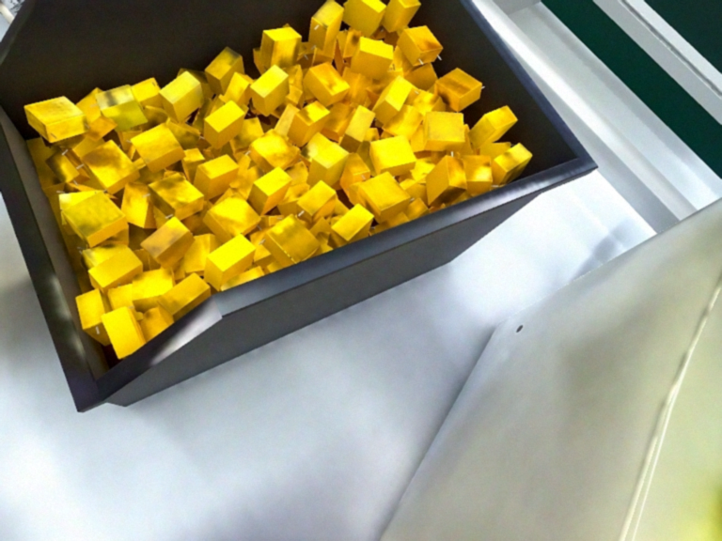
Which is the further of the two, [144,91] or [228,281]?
[144,91]

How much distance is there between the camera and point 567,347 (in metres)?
0.186

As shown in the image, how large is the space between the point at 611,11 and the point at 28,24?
1.492 ft

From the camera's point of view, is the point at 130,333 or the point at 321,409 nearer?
the point at 130,333

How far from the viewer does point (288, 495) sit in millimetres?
222

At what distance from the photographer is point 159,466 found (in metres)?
0.211

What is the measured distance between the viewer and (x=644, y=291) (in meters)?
0.164

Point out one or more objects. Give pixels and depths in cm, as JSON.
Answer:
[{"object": "yellow box capacitor", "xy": [223, 71], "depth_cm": 21.6}]

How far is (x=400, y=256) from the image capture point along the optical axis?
20.3cm

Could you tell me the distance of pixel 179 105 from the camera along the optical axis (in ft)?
0.698

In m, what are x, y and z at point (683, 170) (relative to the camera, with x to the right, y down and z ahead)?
(0.305, -0.095, 0.429)

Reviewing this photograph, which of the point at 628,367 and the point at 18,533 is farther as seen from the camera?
the point at 18,533

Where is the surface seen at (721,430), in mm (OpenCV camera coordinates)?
(94, 42, 118)

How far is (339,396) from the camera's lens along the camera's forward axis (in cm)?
24.9

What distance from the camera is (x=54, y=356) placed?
21.8 centimetres

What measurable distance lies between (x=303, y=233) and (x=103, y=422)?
0.132 metres

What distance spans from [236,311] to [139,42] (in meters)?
0.151

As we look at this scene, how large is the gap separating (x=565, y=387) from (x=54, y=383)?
224 mm
